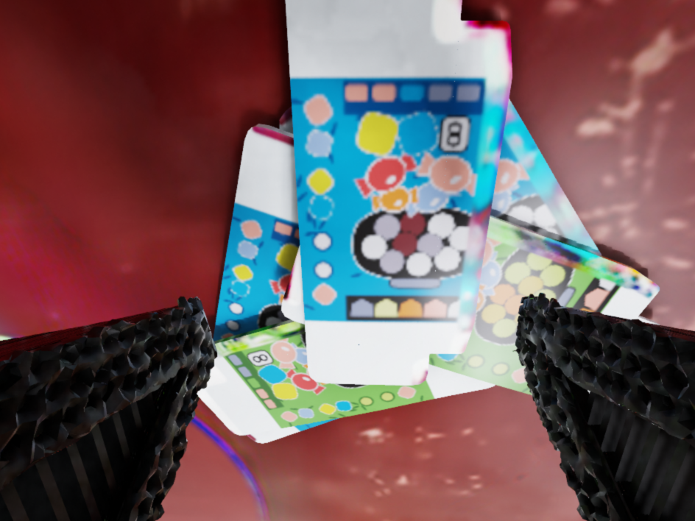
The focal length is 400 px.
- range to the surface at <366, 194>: 12 cm
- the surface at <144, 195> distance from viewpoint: 15 cm
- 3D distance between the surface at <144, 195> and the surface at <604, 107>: 15 cm
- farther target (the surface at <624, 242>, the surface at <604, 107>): the surface at <624, 242>
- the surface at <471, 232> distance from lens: 13 cm
